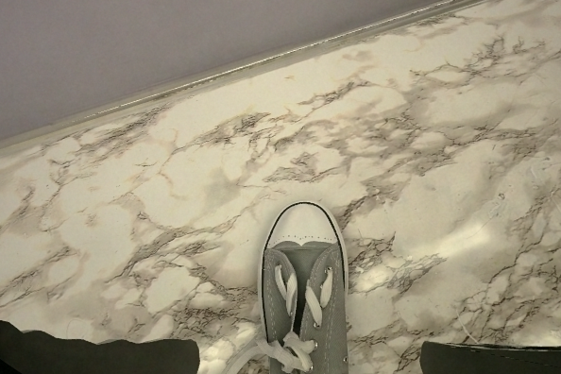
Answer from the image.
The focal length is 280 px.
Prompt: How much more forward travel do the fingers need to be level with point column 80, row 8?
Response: ~0.265 metres.

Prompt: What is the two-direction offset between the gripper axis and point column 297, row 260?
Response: Left by 0.009 metres and down by 0.046 metres.

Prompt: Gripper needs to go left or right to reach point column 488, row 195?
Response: Right.

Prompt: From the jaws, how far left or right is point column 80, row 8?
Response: Left by 0.238 metres.

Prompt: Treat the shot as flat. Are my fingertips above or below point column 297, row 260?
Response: Below.

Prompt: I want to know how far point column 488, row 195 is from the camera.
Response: ~0.319 metres.

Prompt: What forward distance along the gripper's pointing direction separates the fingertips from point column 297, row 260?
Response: ~0.147 metres.

